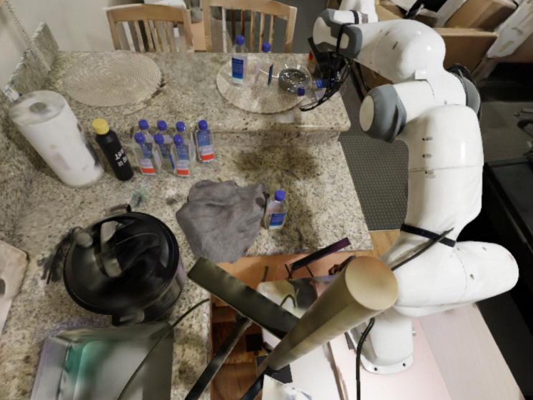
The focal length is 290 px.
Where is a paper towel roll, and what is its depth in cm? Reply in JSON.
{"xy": [65, 140], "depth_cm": 85.2}
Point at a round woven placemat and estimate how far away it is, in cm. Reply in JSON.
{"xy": [94, 79], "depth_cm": 113.5}
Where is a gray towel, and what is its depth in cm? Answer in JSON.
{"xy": [217, 208], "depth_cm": 99.1}
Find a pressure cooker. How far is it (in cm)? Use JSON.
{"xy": [113, 272], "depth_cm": 60.0}
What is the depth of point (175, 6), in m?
1.85
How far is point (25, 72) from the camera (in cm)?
101.1
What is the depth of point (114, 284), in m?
0.61
